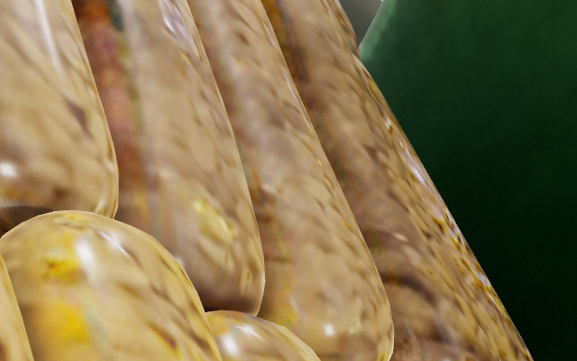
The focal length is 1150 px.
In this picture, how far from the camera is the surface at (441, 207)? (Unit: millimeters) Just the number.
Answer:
366
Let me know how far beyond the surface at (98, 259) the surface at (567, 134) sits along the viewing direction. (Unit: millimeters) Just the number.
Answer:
259
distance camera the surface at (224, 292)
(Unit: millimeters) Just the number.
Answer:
224
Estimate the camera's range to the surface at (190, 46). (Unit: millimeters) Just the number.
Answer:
260
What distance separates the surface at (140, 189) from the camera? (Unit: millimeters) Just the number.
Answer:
219
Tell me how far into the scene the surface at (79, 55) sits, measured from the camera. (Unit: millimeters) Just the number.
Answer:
222
